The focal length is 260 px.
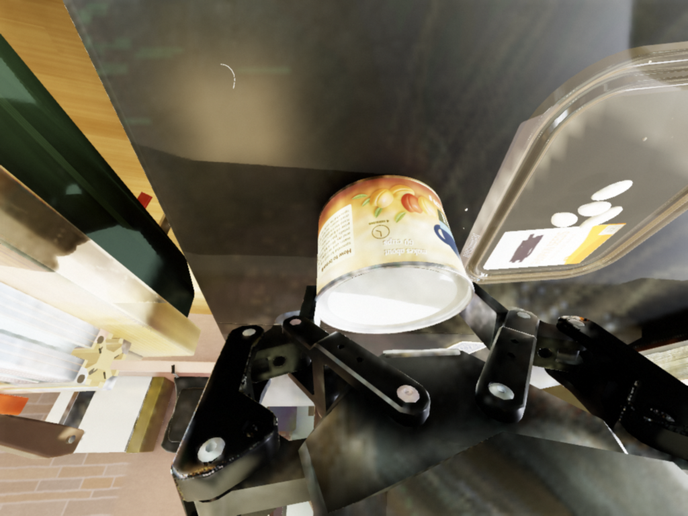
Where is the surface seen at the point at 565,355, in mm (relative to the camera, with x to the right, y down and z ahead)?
(94, 41, 111)

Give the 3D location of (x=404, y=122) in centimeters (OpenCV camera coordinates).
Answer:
(2.8, -6.4, 12.3)

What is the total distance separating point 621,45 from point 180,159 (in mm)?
198

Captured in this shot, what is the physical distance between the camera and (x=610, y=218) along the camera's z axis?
0.565ft

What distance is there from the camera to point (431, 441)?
0.06 metres

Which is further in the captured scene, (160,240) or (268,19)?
(160,240)

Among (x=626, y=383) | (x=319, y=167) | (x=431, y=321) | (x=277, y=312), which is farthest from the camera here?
(x=277, y=312)

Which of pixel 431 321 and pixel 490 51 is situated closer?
pixel 490 51

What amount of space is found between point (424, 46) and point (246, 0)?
6.5cm

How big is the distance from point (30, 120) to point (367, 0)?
174mm

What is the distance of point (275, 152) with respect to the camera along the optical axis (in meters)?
0.13

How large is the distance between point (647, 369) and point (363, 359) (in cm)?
9.1

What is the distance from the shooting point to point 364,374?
78 mm

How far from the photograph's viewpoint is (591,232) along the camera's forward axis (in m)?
0.19

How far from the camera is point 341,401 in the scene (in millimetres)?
78

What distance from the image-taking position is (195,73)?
10.4cm

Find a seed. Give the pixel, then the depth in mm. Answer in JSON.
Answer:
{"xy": [598, 217], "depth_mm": 171}

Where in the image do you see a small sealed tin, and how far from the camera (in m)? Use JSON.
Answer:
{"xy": [353, 240], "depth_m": 0.127}

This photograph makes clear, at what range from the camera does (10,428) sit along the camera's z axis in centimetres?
19.0
